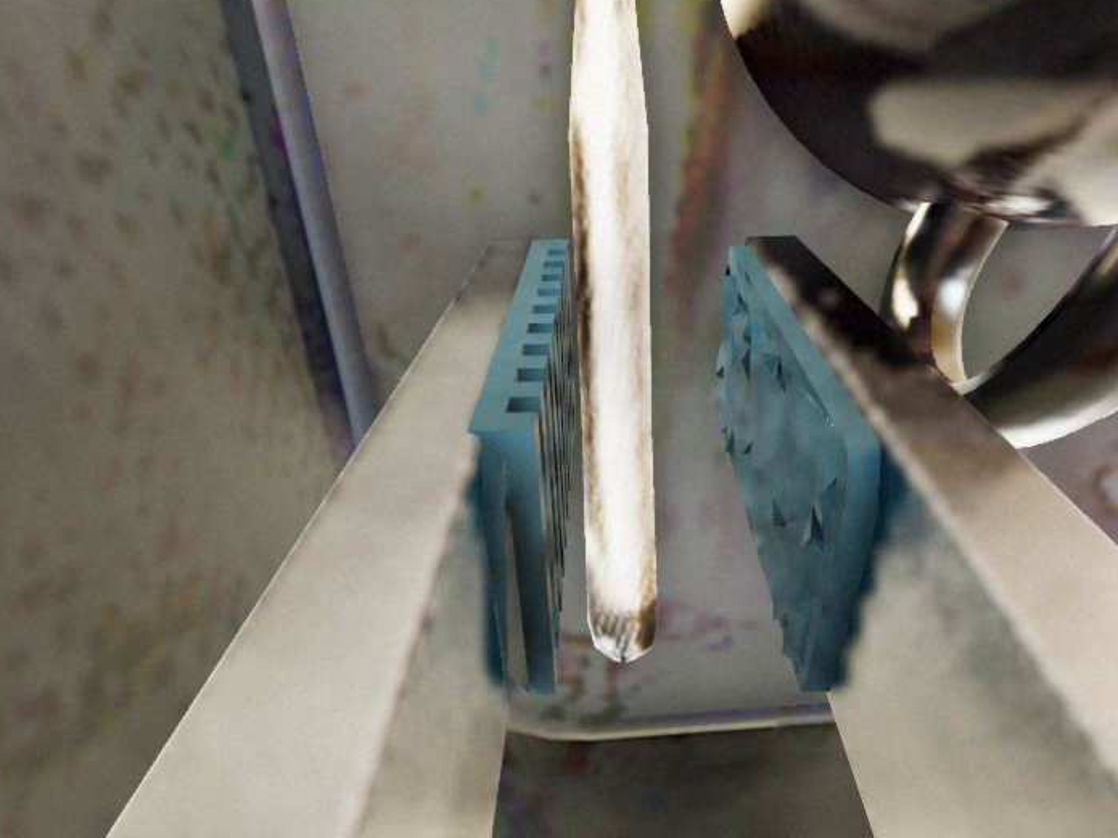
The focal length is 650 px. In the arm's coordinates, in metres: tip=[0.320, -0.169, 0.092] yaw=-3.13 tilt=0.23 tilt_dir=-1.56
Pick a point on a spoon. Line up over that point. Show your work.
Spoon: pixel (600, 134)
Going straight down, the gripper lands at: (638, 321)
Offset right in the picture: about -0.005 m
Offset up in the picture: about 0.023 m
Picture right, in the arm's axes = (cos(yaw), sin(yaw)) = (cos(-3.13), sin(-3.13)) = (-1.000, -0.012)
Picture up, in the arm's axes = (-sin(yaw), cos(yaw)) = (0.012, -1.000)
Move = offset right * picture right + offset up * picture up = -0.005 * (-1.000, -0.012) + 0.023 * (0.012, -1.000) = (0.005, -0.023) m
Target = tip + move = (0.320, -0.169) + (0.005, -0.023) = (0.325, -0.192) m
Distance to move = sqrt(0.005^2 + (-0.023)^2) = 0.024 m
Lined up before moving (within 0.02 m)? 0.024 >= 0.02, so no
